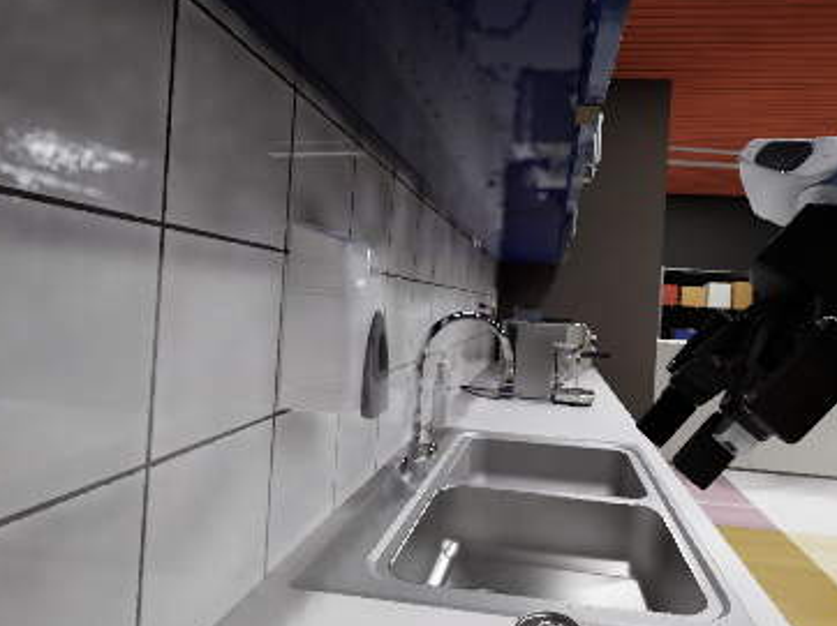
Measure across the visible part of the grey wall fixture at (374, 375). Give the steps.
Real size ~ 13.7 cm
Edges: (374, 311), (374, 417)
Apparent size = 417 - 311 = 106 px
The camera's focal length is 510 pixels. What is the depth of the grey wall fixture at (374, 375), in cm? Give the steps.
Distance from the camera = focal length * real size / apparent size = 510 * 13.7 / 106 = 65.9 cm
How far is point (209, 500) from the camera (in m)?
0.511
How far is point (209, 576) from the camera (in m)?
0.519
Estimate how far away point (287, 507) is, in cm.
67.7
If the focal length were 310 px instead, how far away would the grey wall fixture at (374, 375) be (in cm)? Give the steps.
Distance from the camera = focal length * real size / apparent size = 310 * 13.7 / 106 = 40.1 cm
